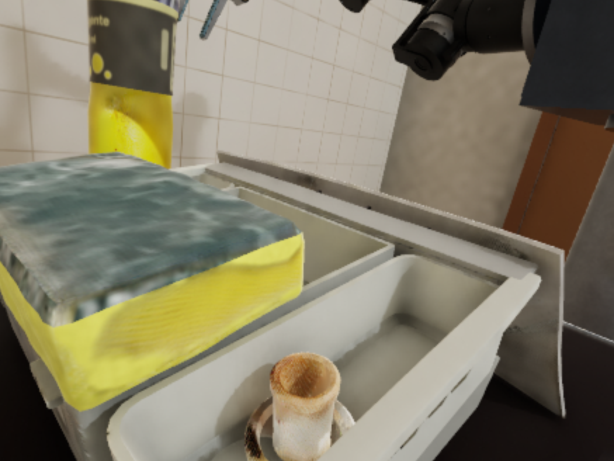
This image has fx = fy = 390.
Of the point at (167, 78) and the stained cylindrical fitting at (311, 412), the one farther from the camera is the point at (167, 78).
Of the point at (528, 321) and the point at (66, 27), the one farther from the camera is the point at (66, 27).
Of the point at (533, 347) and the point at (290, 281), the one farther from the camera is the point at (533, 347).
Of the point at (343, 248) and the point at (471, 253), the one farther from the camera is the point at (343, 248).
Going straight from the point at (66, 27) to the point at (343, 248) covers 1246 millimetres.
